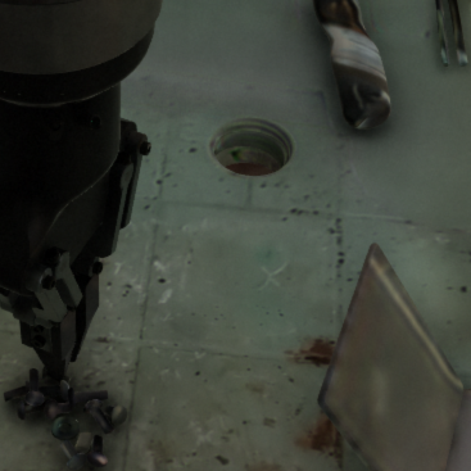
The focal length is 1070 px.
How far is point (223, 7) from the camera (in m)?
0.665
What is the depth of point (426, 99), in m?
0.612
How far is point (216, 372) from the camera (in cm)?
50.4
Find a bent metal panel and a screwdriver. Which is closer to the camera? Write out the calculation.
Bent metal panel: at (449, 439), depth ≈ 47.1 cm
Screwdriver: at (363, 59), depth ≈ 60.0 cm
Depths: 47.1 < 60.0
Closer to the camera: bent metal panel
